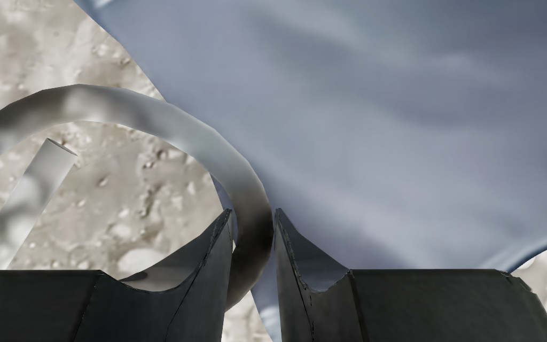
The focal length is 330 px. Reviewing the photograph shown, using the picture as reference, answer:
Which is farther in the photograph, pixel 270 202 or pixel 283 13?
pixel 283 13

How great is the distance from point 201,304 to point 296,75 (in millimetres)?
154

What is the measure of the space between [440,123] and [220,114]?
0.446 ft

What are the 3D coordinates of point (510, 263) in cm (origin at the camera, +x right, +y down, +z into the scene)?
(13.4, 5.2, 18.8)

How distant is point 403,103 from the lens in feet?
0.684

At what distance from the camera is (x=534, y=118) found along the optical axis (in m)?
0.207

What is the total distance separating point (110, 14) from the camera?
18.2cm

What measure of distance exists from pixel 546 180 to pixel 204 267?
21.2 centimetres

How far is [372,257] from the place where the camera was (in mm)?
186

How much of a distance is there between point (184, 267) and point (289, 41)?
0.165 metres

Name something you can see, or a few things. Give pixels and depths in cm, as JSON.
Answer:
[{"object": "curved grey strip", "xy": [241, 191], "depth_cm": 14.6}]

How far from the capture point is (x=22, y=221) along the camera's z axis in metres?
0.148

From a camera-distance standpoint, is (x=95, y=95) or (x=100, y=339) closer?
(x=100, y=339)

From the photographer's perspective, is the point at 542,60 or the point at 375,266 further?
the point at 542,60

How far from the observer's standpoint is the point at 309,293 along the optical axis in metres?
0.061

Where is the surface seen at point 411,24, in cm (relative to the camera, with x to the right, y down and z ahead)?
(8.9, -9.5, 21.6)

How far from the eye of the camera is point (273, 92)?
201 mm

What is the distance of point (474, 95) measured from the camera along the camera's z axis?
212 millimetres
